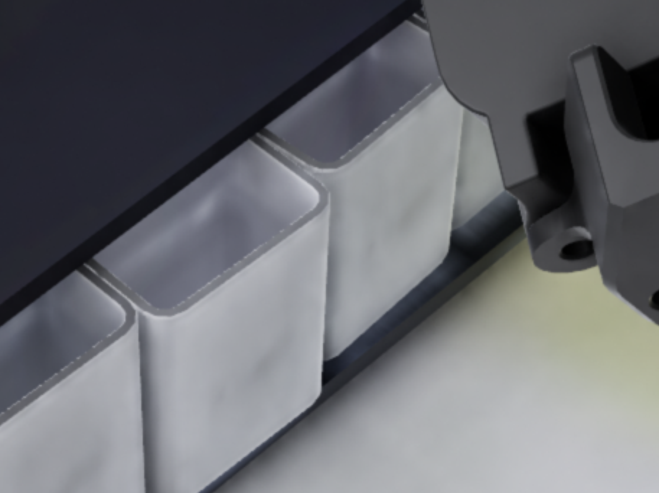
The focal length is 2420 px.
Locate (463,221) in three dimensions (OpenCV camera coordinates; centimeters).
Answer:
(2.3, -0.4, 42.3)

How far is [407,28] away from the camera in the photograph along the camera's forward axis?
391mm

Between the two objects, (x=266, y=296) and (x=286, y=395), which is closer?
(x=266, y=296)

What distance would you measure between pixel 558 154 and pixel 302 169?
0.425 ft

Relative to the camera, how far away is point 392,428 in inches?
15.83

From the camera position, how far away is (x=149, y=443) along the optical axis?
37.2 centimetres

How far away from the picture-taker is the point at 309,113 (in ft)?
1.315

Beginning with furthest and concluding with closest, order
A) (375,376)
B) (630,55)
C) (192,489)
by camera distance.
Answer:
(375,376)
(192,489)
(630,55)

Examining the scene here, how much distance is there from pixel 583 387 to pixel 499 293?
0.080ft

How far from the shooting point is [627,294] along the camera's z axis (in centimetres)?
23.3

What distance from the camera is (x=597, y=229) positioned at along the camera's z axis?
0.749 ft

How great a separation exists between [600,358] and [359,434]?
0.147ft

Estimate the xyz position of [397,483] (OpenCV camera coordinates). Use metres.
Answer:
(0.011, 0.039, 0.395)

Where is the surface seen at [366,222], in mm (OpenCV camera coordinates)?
(6, -4, 385)

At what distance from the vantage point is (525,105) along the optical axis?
238mm

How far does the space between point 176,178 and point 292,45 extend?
0.033m

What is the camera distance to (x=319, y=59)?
37.6cm

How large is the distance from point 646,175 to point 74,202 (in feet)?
0.501

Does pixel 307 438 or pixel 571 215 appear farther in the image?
pixel 307 438

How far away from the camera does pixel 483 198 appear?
42.4 cm

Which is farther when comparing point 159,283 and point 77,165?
point 159,283

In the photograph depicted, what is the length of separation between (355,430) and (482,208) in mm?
50

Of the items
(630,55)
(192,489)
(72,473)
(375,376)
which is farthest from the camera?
(375,376)
